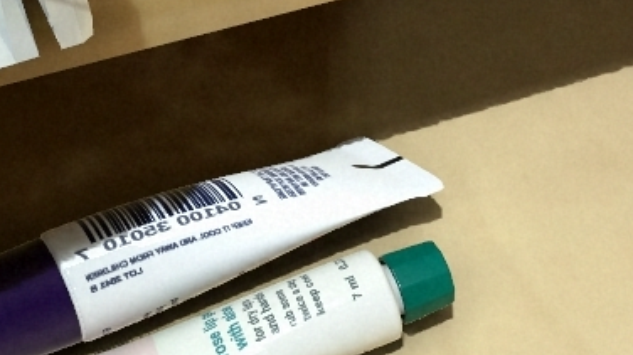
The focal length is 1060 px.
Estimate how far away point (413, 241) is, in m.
0.18
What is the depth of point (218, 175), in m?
0.19
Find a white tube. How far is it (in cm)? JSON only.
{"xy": [61, 285], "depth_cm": 15.4}
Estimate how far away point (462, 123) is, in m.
0.20
